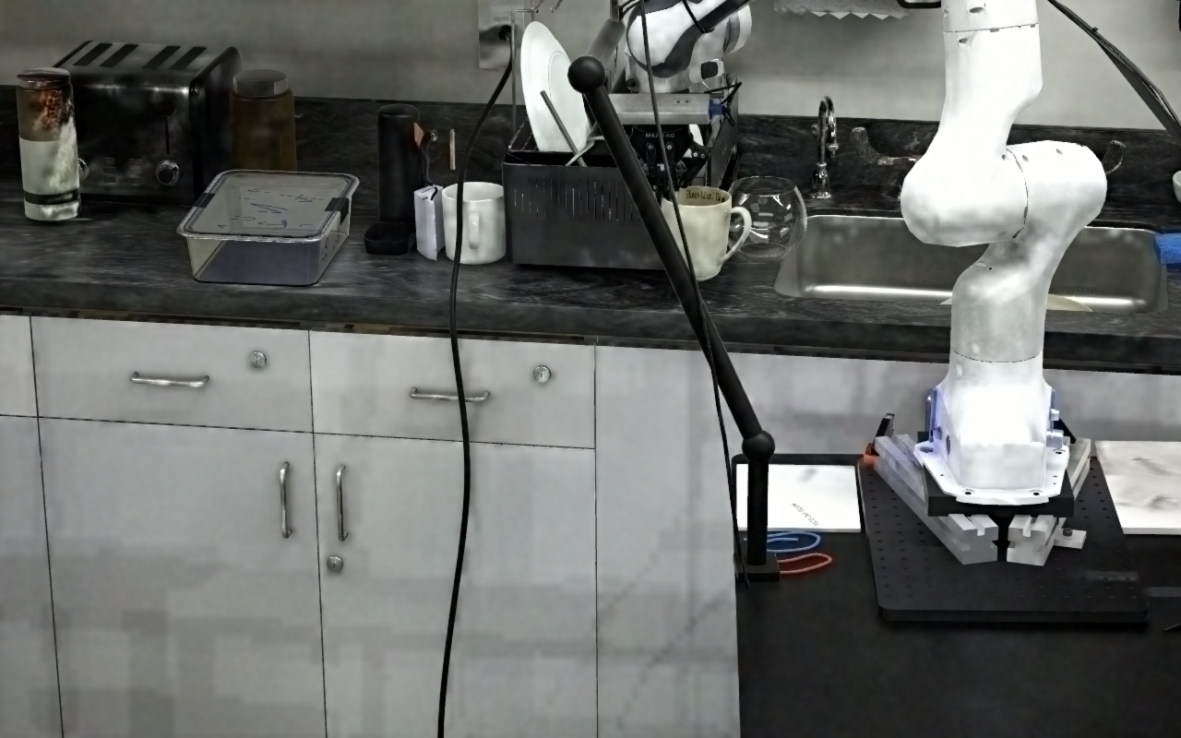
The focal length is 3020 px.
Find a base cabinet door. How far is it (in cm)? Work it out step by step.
Pixel: (198, 507)
Edge pixels: (51, 582), (320, 571)
Apparent span = sqrt((320 - 51)^2 + (582 - 571)^2) = 269 px
Real span ≈ 39.8 cm
Distance = focal length * real span / apparent span = 3020 * 39.8 / 269 = 446.8 cm
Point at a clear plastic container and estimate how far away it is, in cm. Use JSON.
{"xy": [236, 223], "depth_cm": 412.9}
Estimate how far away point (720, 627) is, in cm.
417.1
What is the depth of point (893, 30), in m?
4.456
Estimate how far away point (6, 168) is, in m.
4.637
